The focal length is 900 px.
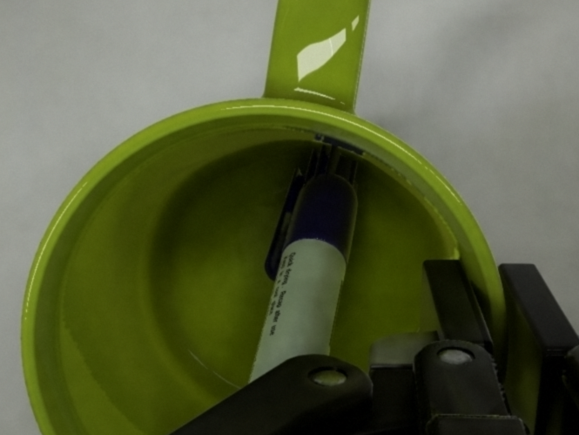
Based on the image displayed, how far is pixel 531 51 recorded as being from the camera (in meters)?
0.273

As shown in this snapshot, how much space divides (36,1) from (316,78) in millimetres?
143

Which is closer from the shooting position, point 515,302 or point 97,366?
point 515,302

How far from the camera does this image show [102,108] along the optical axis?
27.9cm

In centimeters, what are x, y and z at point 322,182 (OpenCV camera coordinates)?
(0.8, -0.8, 21.9)

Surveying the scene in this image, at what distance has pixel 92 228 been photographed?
168 millimetres

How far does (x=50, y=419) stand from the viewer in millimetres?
161

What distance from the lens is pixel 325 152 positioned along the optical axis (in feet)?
0.757

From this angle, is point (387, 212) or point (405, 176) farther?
point (387, 212)

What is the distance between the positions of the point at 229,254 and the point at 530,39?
0.371 feet

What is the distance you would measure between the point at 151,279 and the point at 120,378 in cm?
5.3

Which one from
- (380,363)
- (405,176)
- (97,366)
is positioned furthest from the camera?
(97,366)

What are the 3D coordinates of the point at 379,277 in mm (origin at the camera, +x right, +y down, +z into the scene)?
(25, 16, 246)

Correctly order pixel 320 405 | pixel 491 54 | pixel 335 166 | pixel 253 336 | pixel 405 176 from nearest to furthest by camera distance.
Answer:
pixel 320 405, pixel 405 176, pixel 335 166, pixel 253 336, pixel 491 54

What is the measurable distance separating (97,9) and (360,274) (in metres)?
0.114

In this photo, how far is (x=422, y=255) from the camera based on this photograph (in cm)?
24.5

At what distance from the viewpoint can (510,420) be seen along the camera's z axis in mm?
102

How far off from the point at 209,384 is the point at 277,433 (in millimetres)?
144

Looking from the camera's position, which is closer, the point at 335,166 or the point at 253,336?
the point at 335,166

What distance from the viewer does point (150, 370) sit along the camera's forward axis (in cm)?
22.2

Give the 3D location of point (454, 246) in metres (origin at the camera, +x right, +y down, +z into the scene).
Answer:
(0.030, 0.005, 0.163)

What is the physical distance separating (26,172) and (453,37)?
0.136 metres

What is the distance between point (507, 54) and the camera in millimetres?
273
